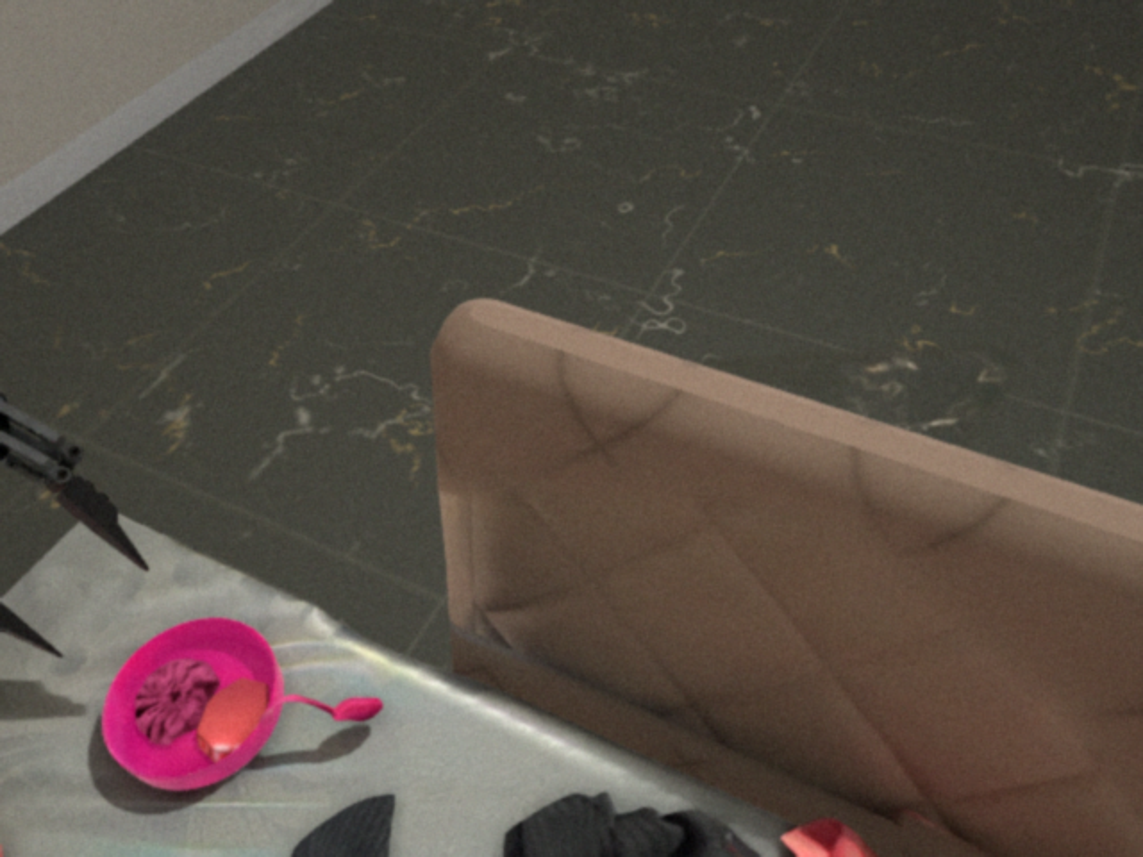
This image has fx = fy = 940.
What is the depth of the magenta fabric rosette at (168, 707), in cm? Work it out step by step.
Real size ≈ 5.2 cm
Endpoints: (150, 742), (194, 658)
Size in pixels = sqrt((194 - 150)^2 + (742 - 658)^2) = 95 px
Depth = focal length * real size / size in pixels = 940 * 5.2 / 95 = 51.5 cm
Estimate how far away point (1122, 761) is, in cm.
42.5
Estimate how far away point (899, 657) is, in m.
0.45
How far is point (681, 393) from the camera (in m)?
0.45
